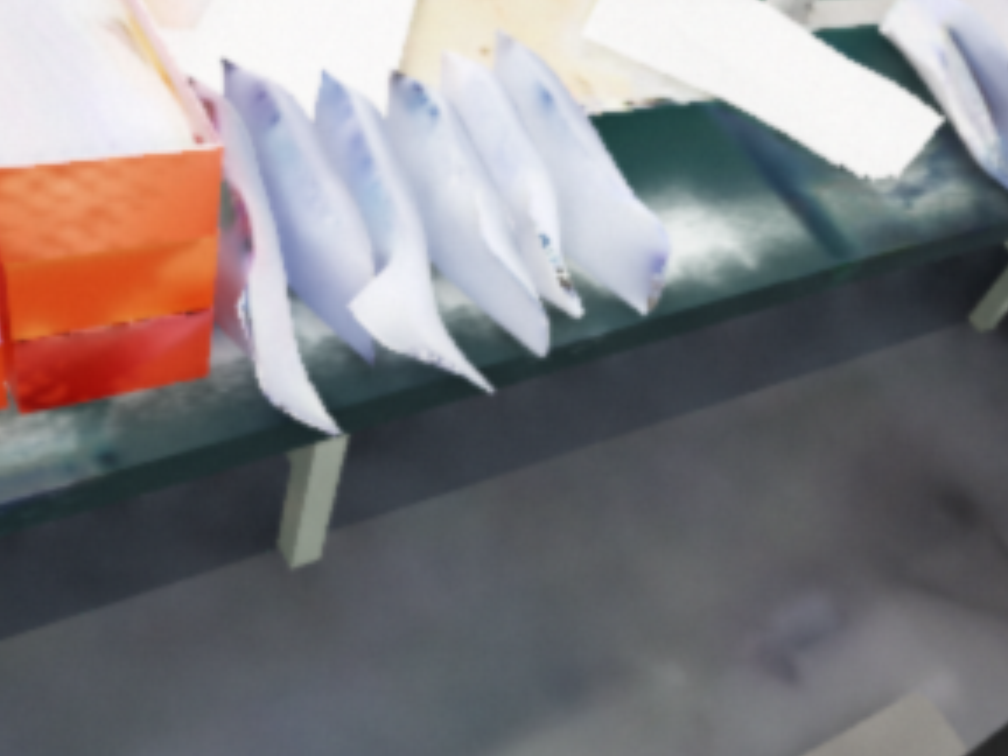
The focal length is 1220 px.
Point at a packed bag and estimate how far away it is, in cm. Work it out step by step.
Pixel: (470, 239)
Opposite edges: (411, 77), (500, 325)
Span in the image = √((500 − 411)² + (325 − 77)²) = 263 px
Real span ≈ 18.7 cm
Depth = focal length × real span ÷ span in the image = 1220 × 18.7 ÷ 263 = 86.7 cm
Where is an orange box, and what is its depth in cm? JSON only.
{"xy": [36, 201], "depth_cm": 59.3}
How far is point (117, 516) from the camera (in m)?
1.539
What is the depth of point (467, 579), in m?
1.669
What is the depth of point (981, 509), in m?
2.111
